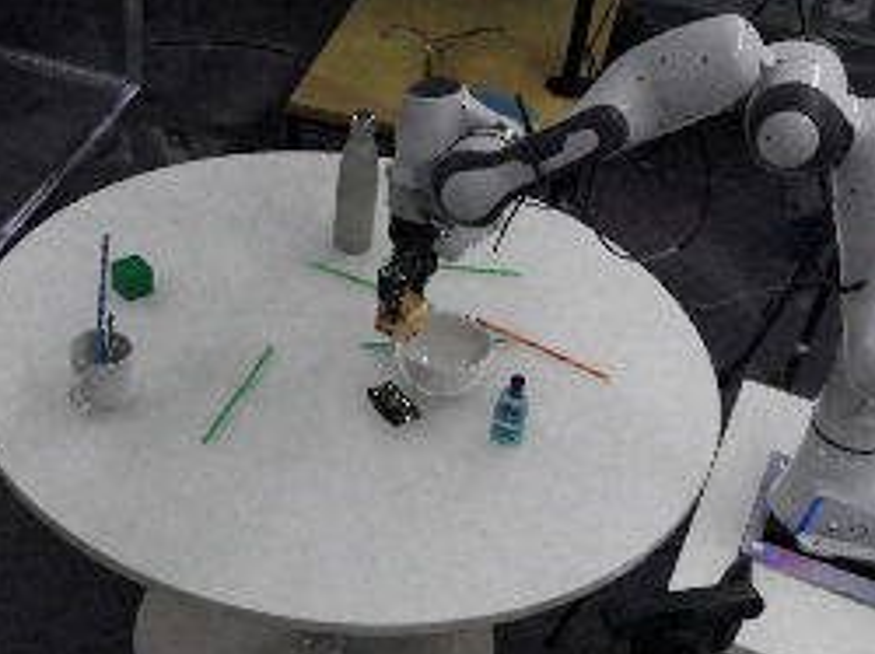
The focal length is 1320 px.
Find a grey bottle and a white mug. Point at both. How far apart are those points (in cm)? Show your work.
Grey bottle: at (348, 201), depth ≈ 222.0 cm
White mug: at (92, 379), depth ≈ 186.3 cm
Gap across the image ≈ 47.9 cm
Depth gap = 222.0 − 186.3 = 35.7 cm
Straight-line distance = √(gap across the image² + depth gap²) = √(47.9² + 35.7²) = 59.7 cm
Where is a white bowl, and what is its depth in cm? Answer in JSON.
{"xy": [463, 340], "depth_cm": 208.7}
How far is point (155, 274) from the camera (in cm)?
218.7
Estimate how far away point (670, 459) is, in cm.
200.8
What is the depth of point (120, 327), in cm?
207.5
